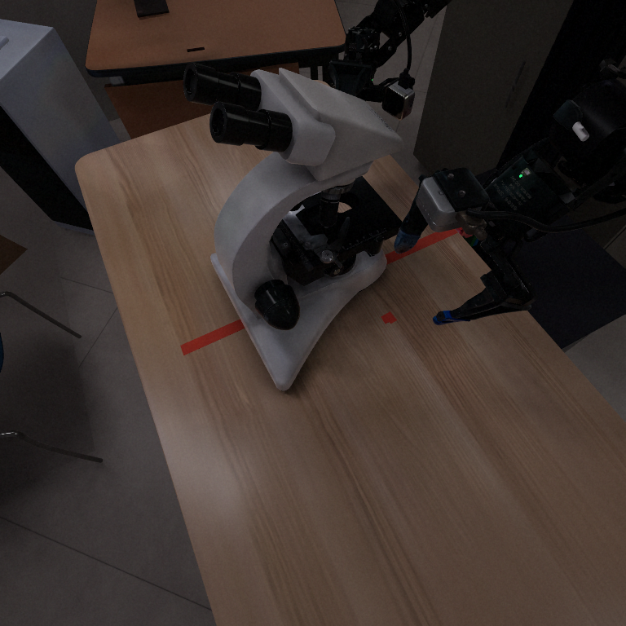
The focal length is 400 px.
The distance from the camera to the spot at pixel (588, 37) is 0.46 metres.
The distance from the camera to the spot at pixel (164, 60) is 1.02 metres.
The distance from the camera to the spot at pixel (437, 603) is 0.47 metres.
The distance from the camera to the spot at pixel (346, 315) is 0.66 metres.
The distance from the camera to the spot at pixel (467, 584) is 0.48 metres.
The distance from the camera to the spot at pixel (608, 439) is 0.55 metres.
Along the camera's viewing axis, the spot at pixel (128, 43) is 1.05 metres out.
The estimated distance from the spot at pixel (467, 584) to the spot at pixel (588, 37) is 0.66 metres.
